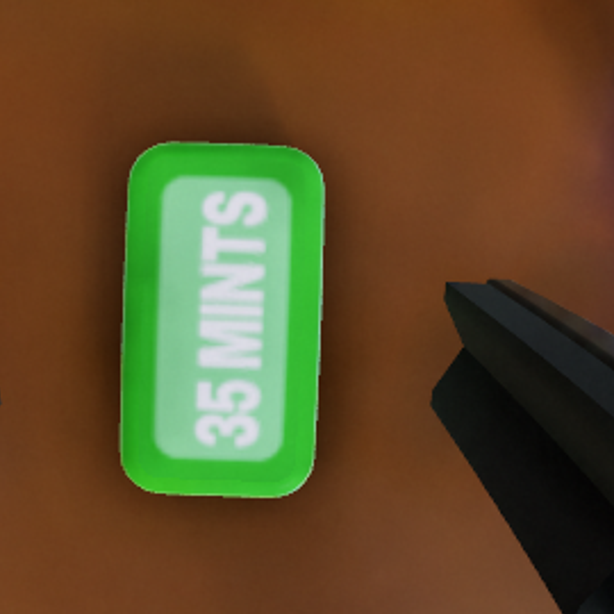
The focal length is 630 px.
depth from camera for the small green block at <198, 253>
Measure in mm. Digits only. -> 134
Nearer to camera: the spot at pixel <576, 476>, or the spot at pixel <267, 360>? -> spot at pixel <576, 476>
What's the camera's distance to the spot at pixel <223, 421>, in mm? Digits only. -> 134
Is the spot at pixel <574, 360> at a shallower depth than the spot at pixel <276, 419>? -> Yes
